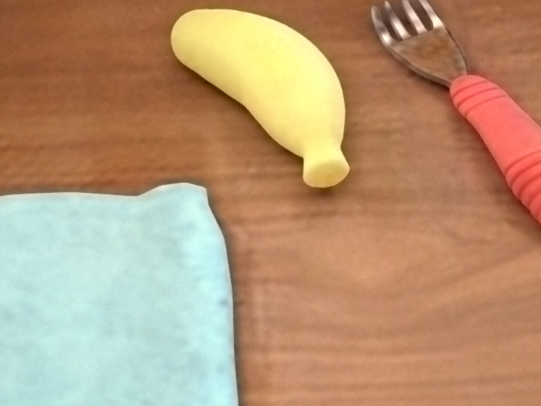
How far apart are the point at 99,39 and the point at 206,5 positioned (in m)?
0.046

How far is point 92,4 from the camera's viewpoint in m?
0.781

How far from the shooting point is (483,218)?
706mm

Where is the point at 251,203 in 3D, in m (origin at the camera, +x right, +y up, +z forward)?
(-0.007, 0.000, 0.709)

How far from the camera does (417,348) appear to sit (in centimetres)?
66.5

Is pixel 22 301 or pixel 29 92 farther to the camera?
pixel 29 92

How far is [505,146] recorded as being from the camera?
0.710m

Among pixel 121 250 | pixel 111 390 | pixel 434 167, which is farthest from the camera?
pixel 434 167

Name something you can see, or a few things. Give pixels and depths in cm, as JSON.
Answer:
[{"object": "yellow banana", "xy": [240, 40], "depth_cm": 72.8}, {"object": "blue napkin", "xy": [14, 353], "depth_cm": 64.7}, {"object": "red handled fork", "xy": [534, 162], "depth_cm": 70.2}]

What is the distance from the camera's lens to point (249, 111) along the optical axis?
28.65 inches

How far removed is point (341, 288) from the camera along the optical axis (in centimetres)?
68.2

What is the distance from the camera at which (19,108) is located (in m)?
0.740

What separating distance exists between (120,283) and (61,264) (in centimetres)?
2.2

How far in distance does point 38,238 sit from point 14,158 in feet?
0.168

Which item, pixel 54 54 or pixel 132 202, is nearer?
pixel 132 202

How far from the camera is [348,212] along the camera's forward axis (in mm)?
707

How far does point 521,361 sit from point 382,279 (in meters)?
0.056

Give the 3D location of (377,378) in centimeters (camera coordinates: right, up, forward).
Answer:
(3.5, -5.7, 65.6)
